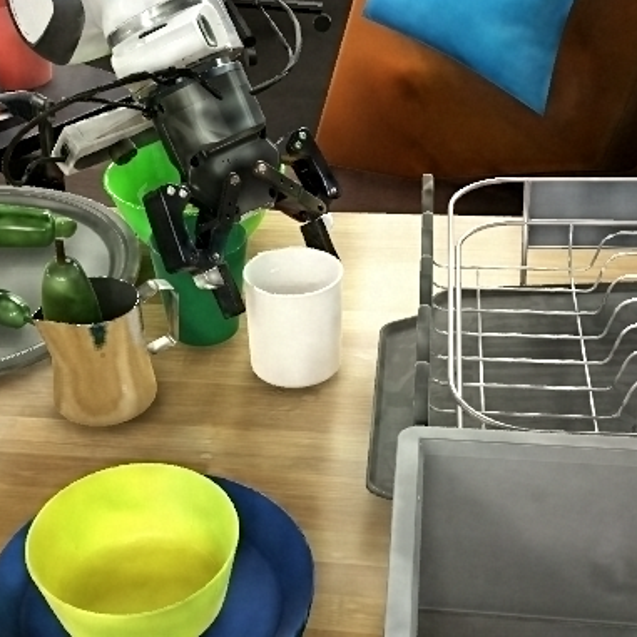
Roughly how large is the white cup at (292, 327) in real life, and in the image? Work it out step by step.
Physical span: about 10.4 cm
Opposite edges: (292, 247), (292, 387)
Span in pixels = 387 - 247 = 140 px
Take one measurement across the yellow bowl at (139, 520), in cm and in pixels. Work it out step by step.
Physical span: about 11.7 cm
Opposite edges: (25, 550), (235, 550)
Span in pixels = 235 - 25 = 210 px
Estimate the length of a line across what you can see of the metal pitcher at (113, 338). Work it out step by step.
Physical span: about 10.6 cm
Opposite edges: (97, 275), (134, 417)
Span in pixels = sqrt((134 - 97)^2 + (417 - 275)^2) = 147 px
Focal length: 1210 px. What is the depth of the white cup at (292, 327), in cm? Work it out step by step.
Distance = focal length * physical span / span in pixels = 1210 * 10.4 / 140 = 89.9 cm
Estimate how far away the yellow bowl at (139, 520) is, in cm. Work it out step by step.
Distance = focal length * physical span / span in pixels = 1210 * 11.7 / 210 = 67.4 cm
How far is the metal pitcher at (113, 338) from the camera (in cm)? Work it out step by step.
Distance = focal length * physical span / span in pixels = 1210 * 10.6 / 147 = 87.3 cm
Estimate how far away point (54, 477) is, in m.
0.813
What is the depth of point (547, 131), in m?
2.627
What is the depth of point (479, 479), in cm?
63.1
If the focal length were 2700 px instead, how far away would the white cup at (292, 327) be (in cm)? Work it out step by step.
Distance = focal length * physical span / span in pixels = 2700 * 10.4 / 140 = 200.6 cm
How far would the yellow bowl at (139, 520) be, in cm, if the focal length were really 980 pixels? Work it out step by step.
Distance = focal length * physical span / span in pixels = 980 * 11.7 / 210 = 54.6 cm
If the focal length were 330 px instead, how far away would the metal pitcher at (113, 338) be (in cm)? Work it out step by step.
Distance = focal length * physical span / span in pixels = 330 * 10.6 / 147 = 23.8 cm
